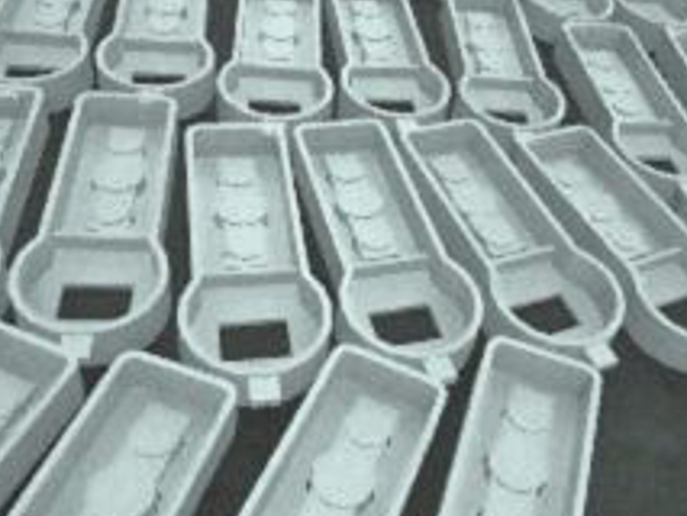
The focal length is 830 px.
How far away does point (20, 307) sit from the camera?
0.117 m

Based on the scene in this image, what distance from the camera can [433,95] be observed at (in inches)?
6.66

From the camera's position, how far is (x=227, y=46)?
0.587 ft

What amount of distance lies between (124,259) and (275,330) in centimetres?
2.7

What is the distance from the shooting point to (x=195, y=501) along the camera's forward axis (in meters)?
0.106

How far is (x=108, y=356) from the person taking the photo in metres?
0.120

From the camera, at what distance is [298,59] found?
17.5 centimetres

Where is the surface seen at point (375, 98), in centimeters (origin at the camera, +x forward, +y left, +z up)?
(16.9, -0.7, 3.3)

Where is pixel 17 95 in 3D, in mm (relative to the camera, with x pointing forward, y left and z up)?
(148, 57, 29)

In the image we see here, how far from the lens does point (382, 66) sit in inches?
6.76

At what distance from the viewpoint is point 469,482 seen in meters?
0.112

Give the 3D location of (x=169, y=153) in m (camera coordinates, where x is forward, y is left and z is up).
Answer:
(0.141, 0.029, 0.018)

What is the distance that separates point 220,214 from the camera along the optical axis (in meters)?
0.138
